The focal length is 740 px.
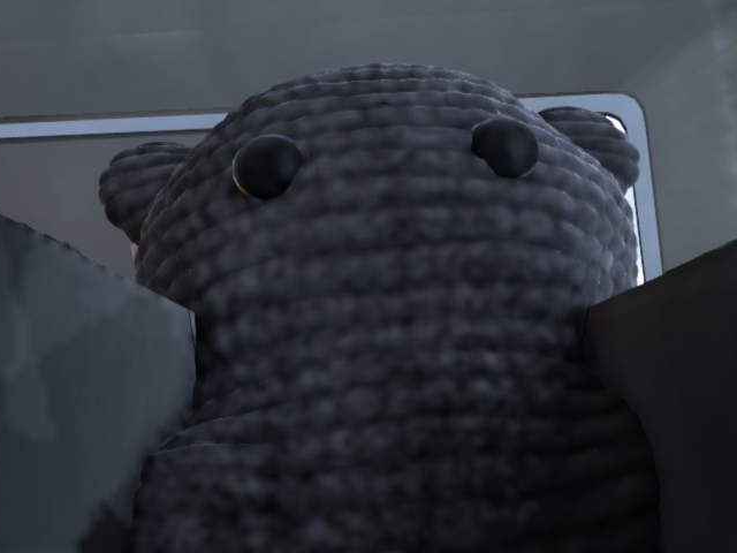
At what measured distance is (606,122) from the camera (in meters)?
0.10

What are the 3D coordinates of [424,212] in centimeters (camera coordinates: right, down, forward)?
(0.5, -0.6, 6.7)

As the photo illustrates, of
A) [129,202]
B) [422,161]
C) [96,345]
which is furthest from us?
[129,202]

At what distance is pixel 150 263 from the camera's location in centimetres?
7.9

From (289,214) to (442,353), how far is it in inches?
0.76

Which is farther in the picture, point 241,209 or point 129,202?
point 129,202

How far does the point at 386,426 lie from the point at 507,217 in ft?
0.08

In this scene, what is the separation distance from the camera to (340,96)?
77 mm

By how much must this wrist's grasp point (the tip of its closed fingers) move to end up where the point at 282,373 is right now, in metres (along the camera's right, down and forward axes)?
(-0.009, 0.004, -0.023)

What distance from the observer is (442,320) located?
2.58 inches

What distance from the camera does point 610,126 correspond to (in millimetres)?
103

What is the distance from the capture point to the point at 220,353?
7.0 centimetres

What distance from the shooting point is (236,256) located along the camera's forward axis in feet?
0.23

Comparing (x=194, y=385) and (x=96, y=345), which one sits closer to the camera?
(x=96, y=345)

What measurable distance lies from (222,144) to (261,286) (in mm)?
19

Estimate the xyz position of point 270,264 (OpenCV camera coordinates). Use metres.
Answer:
(-0.009, -0.001, 0.068)

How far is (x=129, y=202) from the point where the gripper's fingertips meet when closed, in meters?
0.04

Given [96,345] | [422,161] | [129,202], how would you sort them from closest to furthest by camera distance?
[96,345], [422,161], [129,202]

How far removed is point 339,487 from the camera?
0.06 meters

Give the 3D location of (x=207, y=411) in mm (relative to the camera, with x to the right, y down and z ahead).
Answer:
(-14, 12, 66)

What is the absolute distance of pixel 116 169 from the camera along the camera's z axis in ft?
0.33

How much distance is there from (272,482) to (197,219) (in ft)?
0.09

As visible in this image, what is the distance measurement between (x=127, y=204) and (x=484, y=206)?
0.05 metres

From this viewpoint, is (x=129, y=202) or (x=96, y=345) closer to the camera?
(x=96, y=345)

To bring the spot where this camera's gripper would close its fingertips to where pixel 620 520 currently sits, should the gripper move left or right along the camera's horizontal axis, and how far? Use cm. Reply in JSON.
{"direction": "right", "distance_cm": 1.8}
